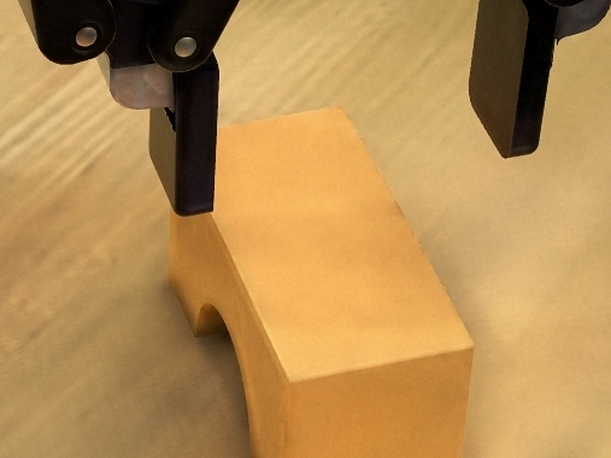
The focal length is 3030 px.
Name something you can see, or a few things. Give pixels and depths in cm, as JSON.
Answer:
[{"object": "wooden arch block", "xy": [295, 270], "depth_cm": 58.7}]

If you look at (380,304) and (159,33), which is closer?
(159,33)

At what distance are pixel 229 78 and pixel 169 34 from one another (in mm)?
163

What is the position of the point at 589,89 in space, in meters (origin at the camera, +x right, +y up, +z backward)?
(0.066, 0.032, -0.700)

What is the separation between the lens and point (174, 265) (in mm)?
636

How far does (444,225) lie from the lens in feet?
2.167

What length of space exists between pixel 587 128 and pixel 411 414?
0.130 meters

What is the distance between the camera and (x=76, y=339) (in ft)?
2.057

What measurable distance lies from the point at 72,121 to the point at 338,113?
0.266 feet

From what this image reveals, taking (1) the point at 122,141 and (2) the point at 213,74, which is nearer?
(2) the point at 213,74

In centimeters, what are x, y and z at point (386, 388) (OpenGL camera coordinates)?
(1.5, -3.0, -57.4)

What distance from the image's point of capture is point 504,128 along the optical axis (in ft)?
1.917

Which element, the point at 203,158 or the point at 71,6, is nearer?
the point at 71,6

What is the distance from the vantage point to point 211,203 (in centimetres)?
56.6

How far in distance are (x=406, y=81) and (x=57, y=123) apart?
8.2 centimetres

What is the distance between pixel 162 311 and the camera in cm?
63.5

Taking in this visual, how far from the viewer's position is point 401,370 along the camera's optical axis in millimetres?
573

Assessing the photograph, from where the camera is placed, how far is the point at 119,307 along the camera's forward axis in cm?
63.5
